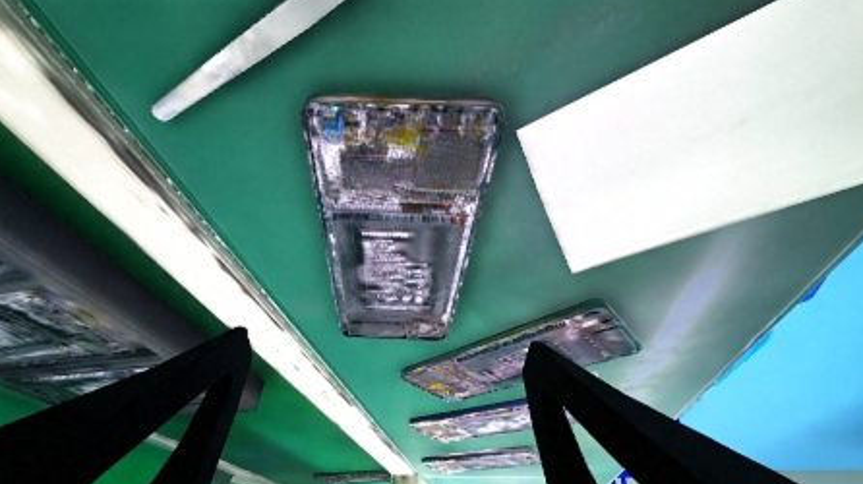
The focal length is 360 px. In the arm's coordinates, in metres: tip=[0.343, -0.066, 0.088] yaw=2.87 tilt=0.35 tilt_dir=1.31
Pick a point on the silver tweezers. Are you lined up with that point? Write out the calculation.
Silver tweezers: at (281, 22)
Going straight down, the gripper lands at: (394, 208)
Error right in the image ≈ -0.035 m
Error up in the image ≈ 0.071 m
Image right, in the arm's axes = (cos(yaw), sin(yaw)) = (cos(2.87), sin(2.87)) = (-0.963, 0.268)
Image up, in the arm's axes = (-sin(yaw), cos(yaw)) = (-0.268, -0.963)
Move = error right * image right + error up * image up = -0.035 * (-0.963, 0.268) + 0.071 * (-0.268, -0.963) = (0.015, -0.078) m
Goal = tip + move = (0.343, -0.066) + (0.015, -0.078) = (0.358, -0.144) m
Distance to move = sqrt(0.015^2 + (-0.078)^2) = 0.079 m
Lined up (within 0.02 m)? 0.079 >= 0.02, so no
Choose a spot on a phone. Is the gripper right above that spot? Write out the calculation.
Phone: at (370, 182)
Going straight down, the gripper lands at: (394, 208)
Error right in the image ≈ -0.010 m
Error up in the image ≈ 0.014 m
Image right, in the arm's axes = (cos(yaw), sin(yaw)) = (cos(2.87), sin(2.87)) = (-0.963, 0.268)
Image up, in the arm's axes = (-sin(yaw), cos(yaw)) = (-0.268, -0.963)
Move = error right * image right + error up * image up = -0.010 * (-0.963, 0.268) + 0.014 * (-0.268, -0.963) = (0.006, -0.016) m
Goal = tip + move = (0.343, -0.066) + (0.006, -0.016) = (0.349, -0.082) m
Distance to move = sqrt(0.006^2 + (-0.016)^2) = 0.017 m
Lined up (within 0.02 m)? 0.017 < 0.02, so yes
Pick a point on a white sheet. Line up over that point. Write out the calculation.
White sheet: at (726, 97)
Going straight down, the gripper lands at: (394, 208)
Error right in the image ≈ 0.113 m
Error up in the image ≈ 0.051 m
Image right, in the arm's axes = (cos(yaw), sin(yaw)) = (cos(2.87), sin(2.87)) = (-0.963, 0.268)
Image up, in the arm's axes = (-sin(yaw), cos(yaw)) = (-0.268, -0.963)
Move = error right * image right + error up * image up = 0.113 * (-0.963, 0.268) + 0.051 * (-0.268, -0.963) = (-0.122, -0.019) m
Goal = tip + move = (0.343, -0.066) + (-0.122, -0.019) = (0.221, -0.085) m
Distance to move = sqrt((-0.122)^2 + (-0.019)^2) = 0.123 m
Lined up already (within 0.02 m)? 0.123 >= 0.02, so no
